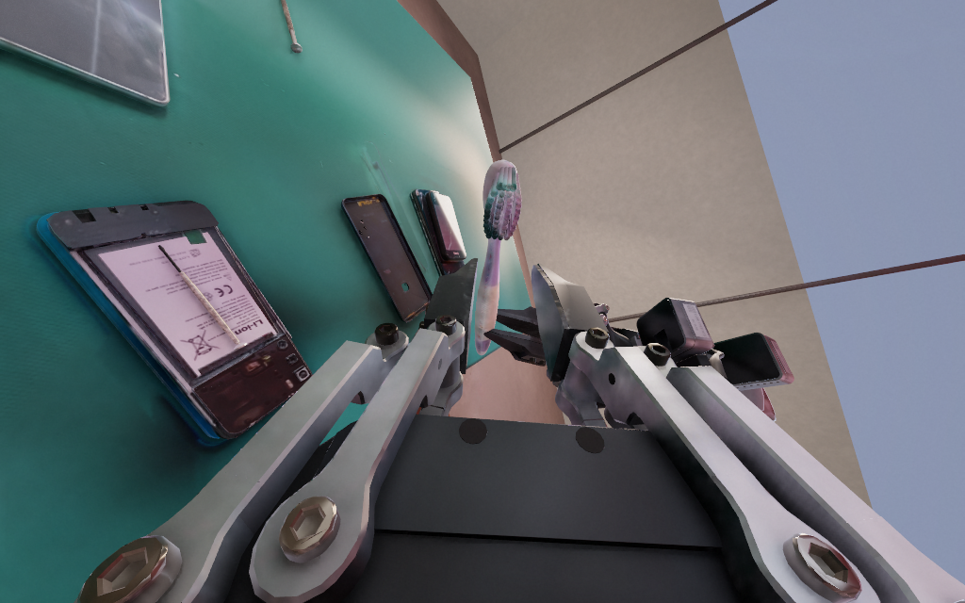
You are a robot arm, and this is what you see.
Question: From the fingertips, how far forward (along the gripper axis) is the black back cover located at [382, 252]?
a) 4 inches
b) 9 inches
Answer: b)

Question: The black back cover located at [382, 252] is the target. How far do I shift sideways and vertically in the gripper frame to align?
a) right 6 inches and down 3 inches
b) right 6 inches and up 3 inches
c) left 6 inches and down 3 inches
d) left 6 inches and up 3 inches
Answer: c)

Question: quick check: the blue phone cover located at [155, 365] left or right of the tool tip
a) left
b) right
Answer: a)

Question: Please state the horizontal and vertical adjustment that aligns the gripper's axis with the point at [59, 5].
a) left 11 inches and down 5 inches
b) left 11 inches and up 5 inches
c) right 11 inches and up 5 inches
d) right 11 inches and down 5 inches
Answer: b)

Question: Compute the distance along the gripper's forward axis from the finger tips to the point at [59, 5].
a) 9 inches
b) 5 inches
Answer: b)

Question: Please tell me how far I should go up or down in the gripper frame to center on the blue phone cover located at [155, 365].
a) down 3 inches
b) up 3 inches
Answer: a)

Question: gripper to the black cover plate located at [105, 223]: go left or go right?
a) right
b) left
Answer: b)

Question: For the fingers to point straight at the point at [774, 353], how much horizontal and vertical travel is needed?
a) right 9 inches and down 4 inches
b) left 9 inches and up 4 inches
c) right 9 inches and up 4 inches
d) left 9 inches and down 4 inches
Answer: a)

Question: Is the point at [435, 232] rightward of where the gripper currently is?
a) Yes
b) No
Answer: b)

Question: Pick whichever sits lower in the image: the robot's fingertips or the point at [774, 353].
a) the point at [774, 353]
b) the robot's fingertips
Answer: a)

